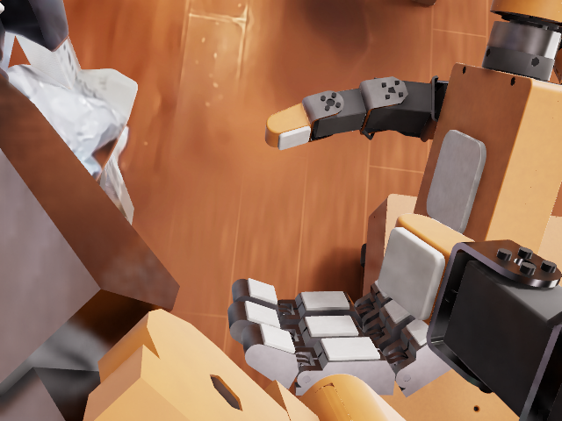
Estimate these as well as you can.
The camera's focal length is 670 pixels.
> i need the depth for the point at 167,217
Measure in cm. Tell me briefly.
Close to 153.8 cm.
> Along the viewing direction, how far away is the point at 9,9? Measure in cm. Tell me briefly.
Depth: 51.4 cm.
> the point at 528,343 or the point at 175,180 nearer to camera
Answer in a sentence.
It looks like the point at 528,343 is nearer.
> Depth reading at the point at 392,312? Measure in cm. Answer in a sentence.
The point at 392,312 sits about 45.6 cm away.
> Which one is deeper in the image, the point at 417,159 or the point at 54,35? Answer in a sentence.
The point at 417,159 is farther.
